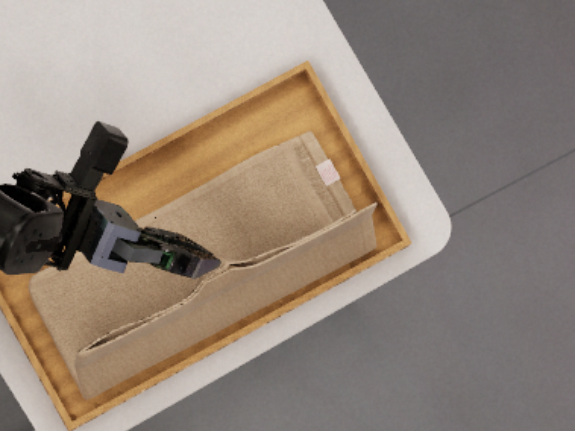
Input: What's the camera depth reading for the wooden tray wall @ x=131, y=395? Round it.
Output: 4.6 m
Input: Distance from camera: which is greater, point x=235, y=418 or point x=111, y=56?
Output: Point x=235, y=418
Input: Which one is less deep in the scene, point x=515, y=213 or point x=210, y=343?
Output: Point x=210, y=343
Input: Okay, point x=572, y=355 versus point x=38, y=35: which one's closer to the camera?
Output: Point x=38, y=35
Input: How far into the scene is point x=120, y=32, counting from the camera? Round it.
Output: 4.7 m
